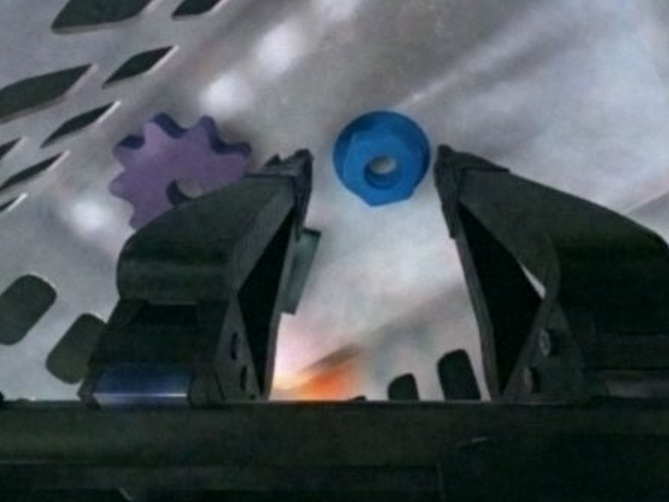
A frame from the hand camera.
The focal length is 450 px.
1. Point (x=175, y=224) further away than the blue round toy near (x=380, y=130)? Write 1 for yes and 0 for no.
0
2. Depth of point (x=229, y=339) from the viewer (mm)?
79 millimeters.
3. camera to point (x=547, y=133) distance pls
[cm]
14.9 centimeters.
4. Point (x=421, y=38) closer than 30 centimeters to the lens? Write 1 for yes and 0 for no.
1
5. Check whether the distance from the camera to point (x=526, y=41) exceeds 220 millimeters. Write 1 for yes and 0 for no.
0
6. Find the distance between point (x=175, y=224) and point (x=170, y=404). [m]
0.033 meters.
